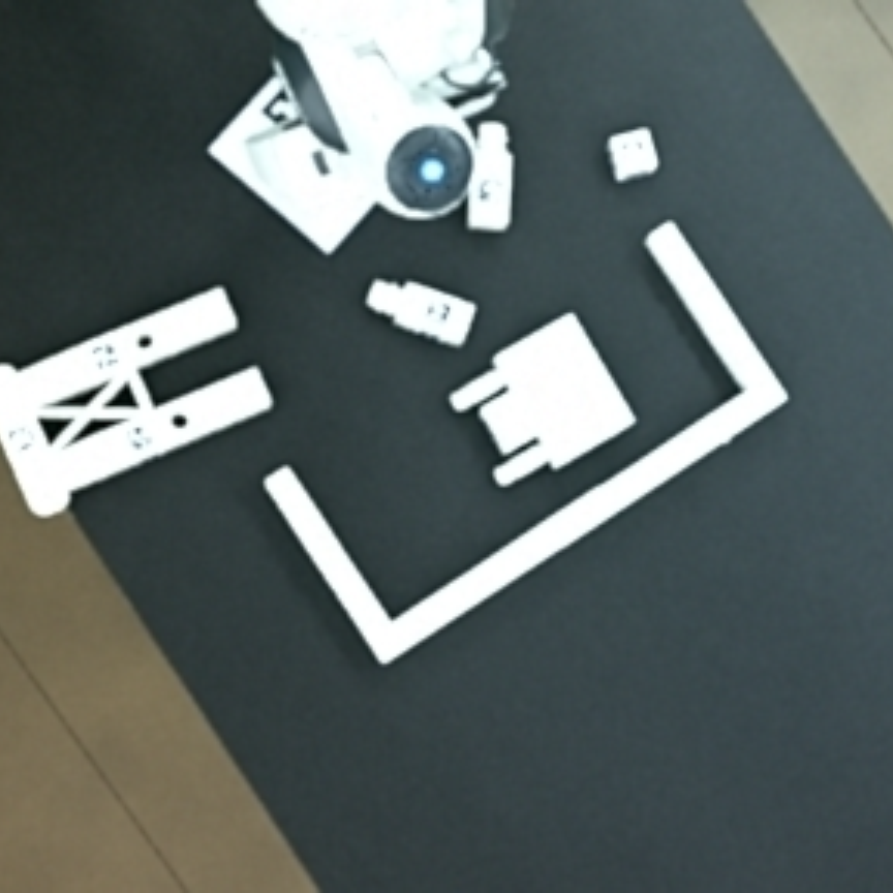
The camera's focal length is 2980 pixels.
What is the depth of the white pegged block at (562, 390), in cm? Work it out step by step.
Real size ~ 10.2 cm
Edges: (493, 431), (601, 368)
Size in the image = sqrt((601 - 493)**2 + (431 - 368)**2) = 125 px
Depth = focal length * real size / size in the image = 2980 * 10.2 / 125 = 243.2 cm
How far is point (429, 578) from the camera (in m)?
2.416
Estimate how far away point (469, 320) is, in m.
2.443
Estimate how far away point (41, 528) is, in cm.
309.7
